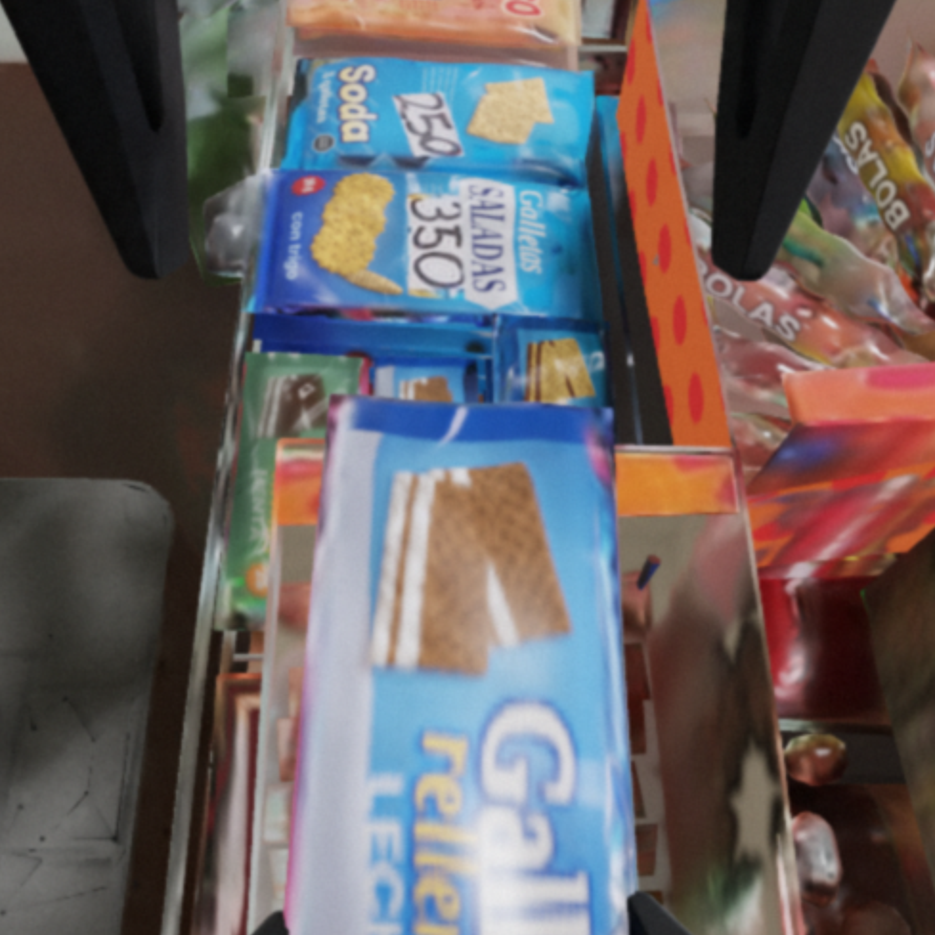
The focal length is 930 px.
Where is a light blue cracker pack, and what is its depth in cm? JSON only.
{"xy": [339, 117], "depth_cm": 35.8}
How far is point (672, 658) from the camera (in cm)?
26.0
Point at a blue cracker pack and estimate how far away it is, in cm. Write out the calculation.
Location: (480, 247)
Edges: (250, 240), (596, 260)
Apparent size = √((596 - 250)² + (260 - 240)²) = 347 px
True size ≈ 12.8 cm
Depth = focal length × true size / apparent size = 930 × 12.8 / 347 = 34.3 cm
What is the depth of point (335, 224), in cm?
33.6
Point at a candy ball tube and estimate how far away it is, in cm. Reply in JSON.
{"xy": [922, 236], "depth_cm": 27.1}
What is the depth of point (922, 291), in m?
0.283
